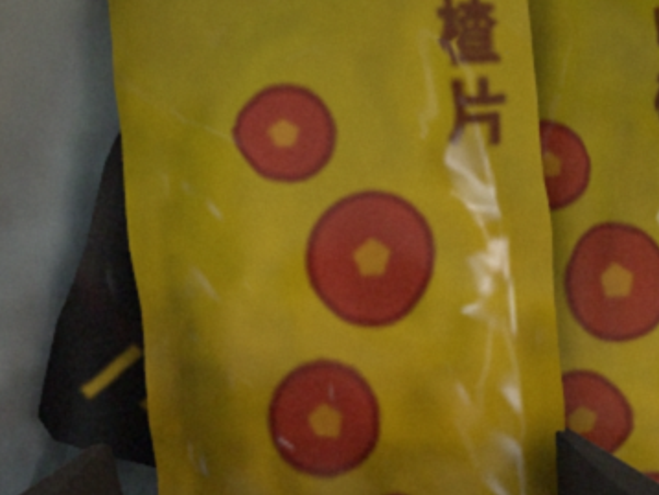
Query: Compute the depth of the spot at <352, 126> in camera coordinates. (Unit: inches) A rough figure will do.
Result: 4
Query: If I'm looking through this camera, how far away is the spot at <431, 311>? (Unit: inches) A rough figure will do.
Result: 4
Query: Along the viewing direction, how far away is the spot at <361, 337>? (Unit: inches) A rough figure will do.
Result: 4
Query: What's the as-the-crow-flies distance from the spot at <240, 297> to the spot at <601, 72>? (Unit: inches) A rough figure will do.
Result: 3
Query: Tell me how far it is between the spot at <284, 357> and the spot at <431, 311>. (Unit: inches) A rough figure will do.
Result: 1
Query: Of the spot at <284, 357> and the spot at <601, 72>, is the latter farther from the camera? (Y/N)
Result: Y.
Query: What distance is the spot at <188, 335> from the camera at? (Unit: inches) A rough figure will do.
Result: 4
